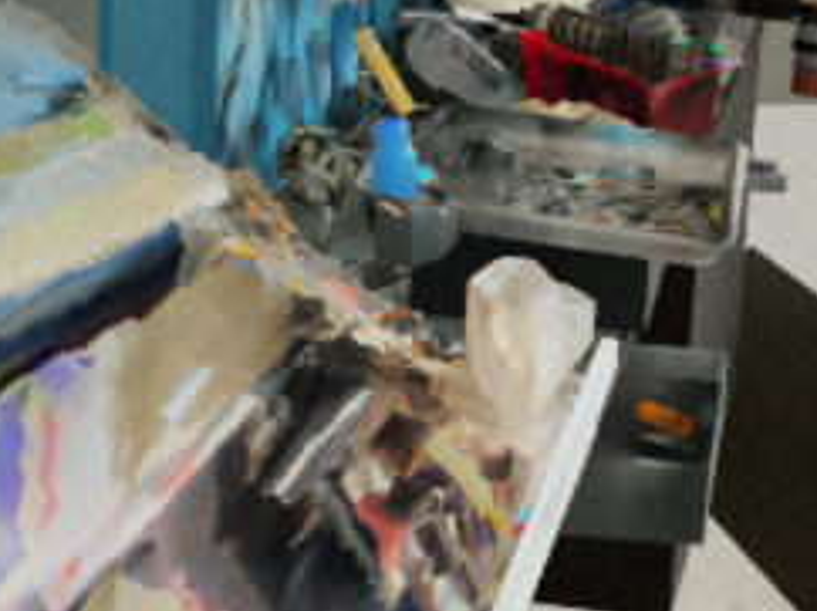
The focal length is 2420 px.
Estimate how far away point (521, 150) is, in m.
2.837
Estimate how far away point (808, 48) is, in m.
3.381
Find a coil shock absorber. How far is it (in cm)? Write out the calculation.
Position in the image: (558, 28)
Edges: (520, 11), (701, 73)
Apparent size = sqrt((701 - 520)^2 + (73 - 11)^2) = 191 px
True size ≈ 27.7 cm
Depth = focal length * true size / apparent size = 2420 * 27.7 / 191 = 351.0 cm
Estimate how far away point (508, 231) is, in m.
2.584
